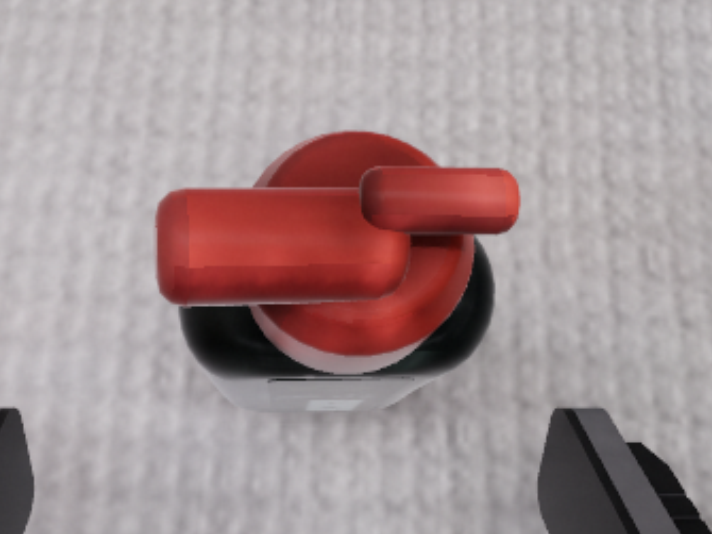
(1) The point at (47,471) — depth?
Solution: 6.8 in
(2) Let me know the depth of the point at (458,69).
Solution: 8.3 in
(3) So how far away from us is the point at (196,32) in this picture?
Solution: 8.2 in
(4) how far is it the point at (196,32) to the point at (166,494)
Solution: 4.9 in
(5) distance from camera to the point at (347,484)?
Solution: 7.1 in
